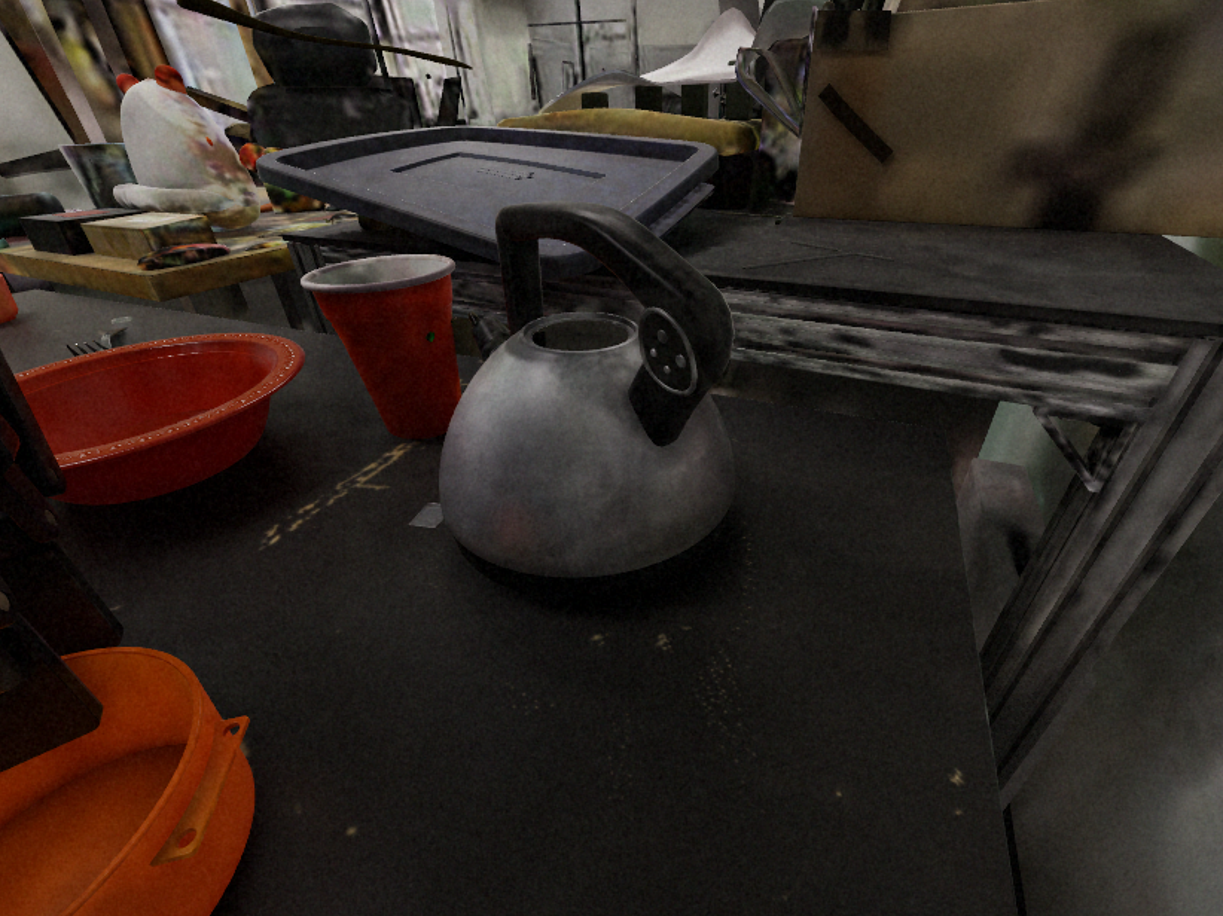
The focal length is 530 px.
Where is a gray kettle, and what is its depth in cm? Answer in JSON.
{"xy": [594, 466], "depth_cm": 18.9}
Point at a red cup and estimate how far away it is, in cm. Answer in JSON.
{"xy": [381, 315], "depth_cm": 27.5}
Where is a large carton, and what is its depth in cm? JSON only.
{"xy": [1196, 131], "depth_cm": 40.9}
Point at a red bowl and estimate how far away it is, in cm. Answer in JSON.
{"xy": [90, 405], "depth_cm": 32.4}
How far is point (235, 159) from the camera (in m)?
0.815
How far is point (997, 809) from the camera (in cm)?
14.8
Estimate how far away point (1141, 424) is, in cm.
30.4
